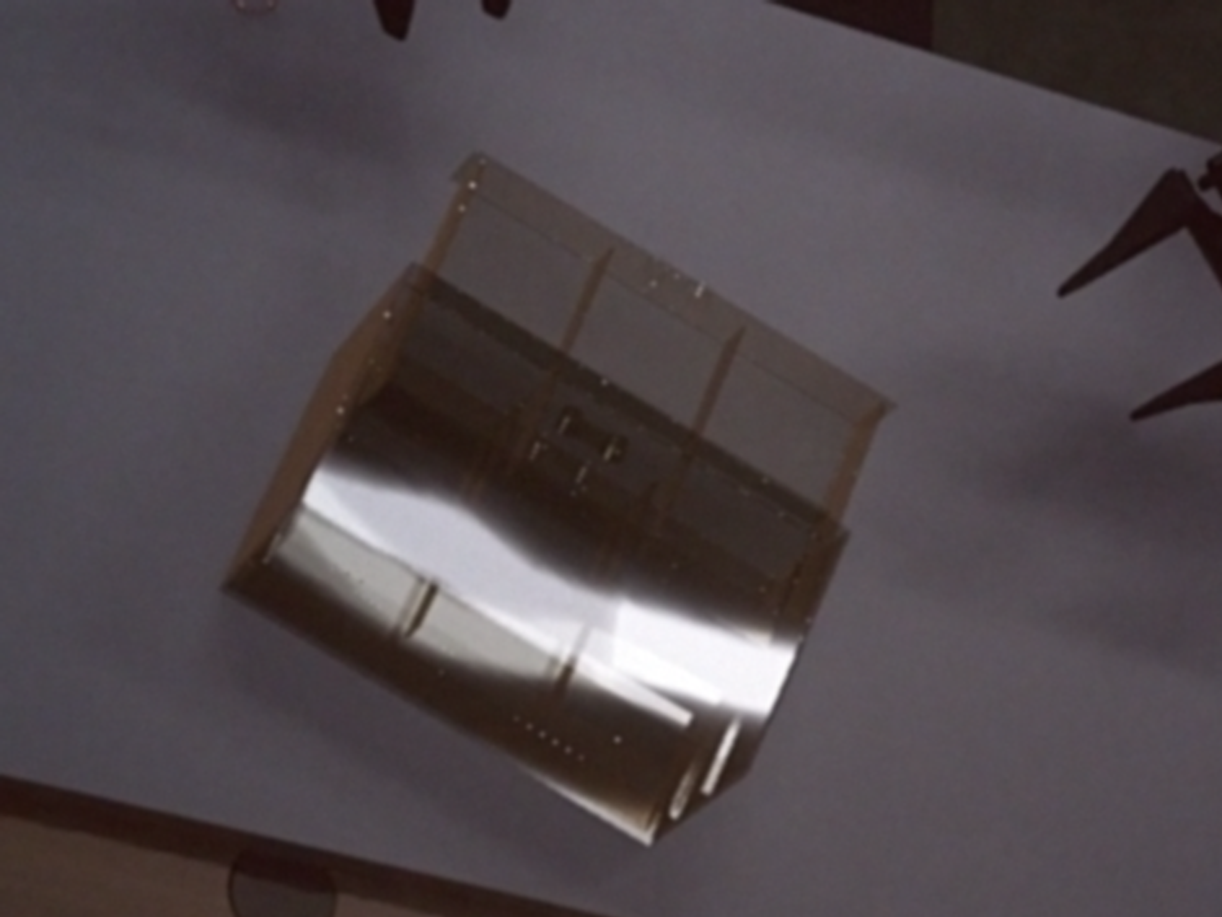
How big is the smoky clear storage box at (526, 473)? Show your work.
Actual size ~ 24.6 cm
Endpoints: (331, 357), (804, 638)
Apparent size = sqrt((804 - 331)**2 + (638 - 357)**2) = 550 px
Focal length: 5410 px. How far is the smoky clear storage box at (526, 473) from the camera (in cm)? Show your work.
Distance from the camera = focal length * actual size / apparent size = 5410 * 24.6 / 550 = 242.0 cm
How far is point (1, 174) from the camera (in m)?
2.445
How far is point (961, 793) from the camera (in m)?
2.561
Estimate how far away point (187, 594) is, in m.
2.408
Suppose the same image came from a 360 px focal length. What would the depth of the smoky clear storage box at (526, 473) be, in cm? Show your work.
Distance from the camera = focal length * actual size / apparent size = 360 * 24.6 / 550 = 16.1 cm
